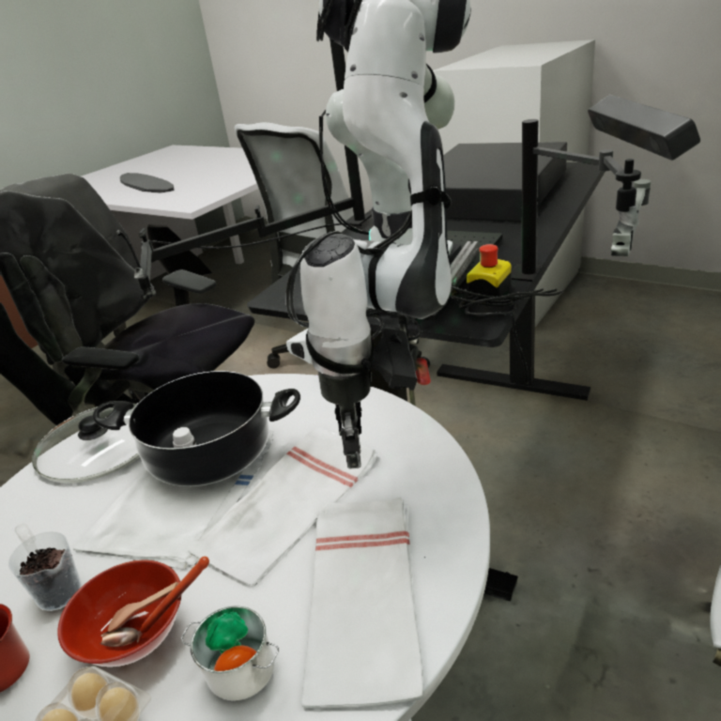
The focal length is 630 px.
### Calculate the distance from the red striped tea towel at (364,648) to the black pot at (232,443). Report lengths in m. A rough figure will do. Just the number.
0.4

### Calculate the distance from point (271,199) to the red bowl at (99,604). Report lengths in m. A rough figure will do. Just the number.
1.8

### Which of the black pot at (232,443) and the red striped tea towel at (364,648) is at the greater distance from the camera?
black pot

### Distance to point (716,713) exceeds distance to the red bowl at (99,604) by how much, in m? A rough figure will do. Just the number.
0.5

